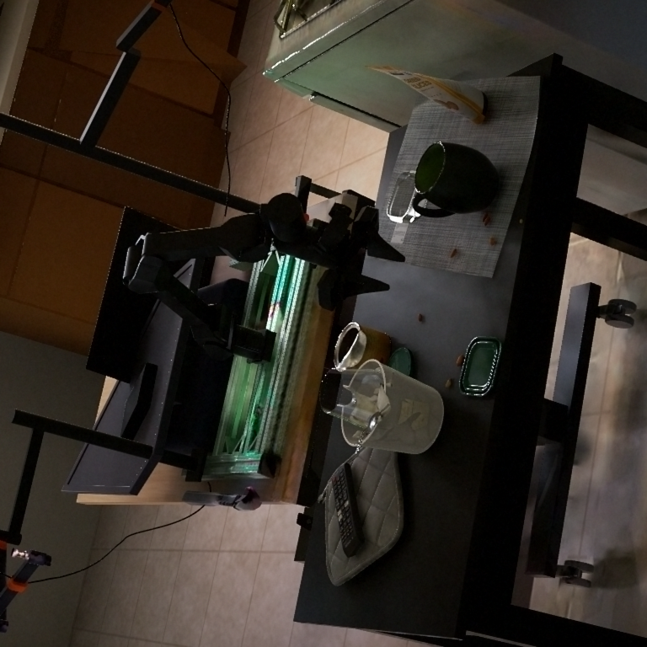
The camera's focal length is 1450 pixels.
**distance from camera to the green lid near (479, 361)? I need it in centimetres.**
217 centimeters.

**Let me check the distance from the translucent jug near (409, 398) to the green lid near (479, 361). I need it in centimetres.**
12 centimeters.

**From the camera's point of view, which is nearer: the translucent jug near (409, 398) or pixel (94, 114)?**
The translucent jug near (409, 398).

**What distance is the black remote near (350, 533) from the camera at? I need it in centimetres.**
229 centimeters.

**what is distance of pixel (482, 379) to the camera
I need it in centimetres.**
215 centimeters.

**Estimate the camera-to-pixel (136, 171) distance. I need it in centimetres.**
297 centimeters.

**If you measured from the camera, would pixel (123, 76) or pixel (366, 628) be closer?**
Pixel (366, 628).

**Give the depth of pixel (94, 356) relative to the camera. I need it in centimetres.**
309 centimeters.

